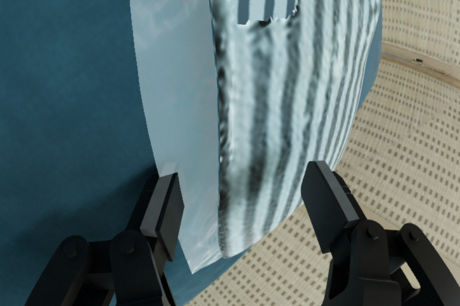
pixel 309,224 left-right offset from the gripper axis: 167 mm right
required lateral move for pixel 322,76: Right
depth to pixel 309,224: 370 mm
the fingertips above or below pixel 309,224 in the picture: Above
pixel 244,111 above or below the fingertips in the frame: Above
